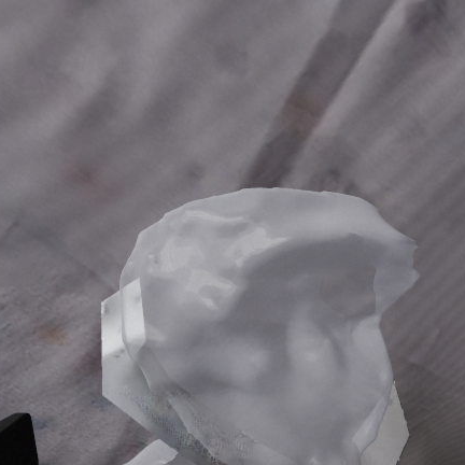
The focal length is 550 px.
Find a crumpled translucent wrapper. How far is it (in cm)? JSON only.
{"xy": [283, 296], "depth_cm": 12.2}
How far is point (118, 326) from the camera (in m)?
0.123
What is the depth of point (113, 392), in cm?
11.9
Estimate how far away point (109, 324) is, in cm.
12.3
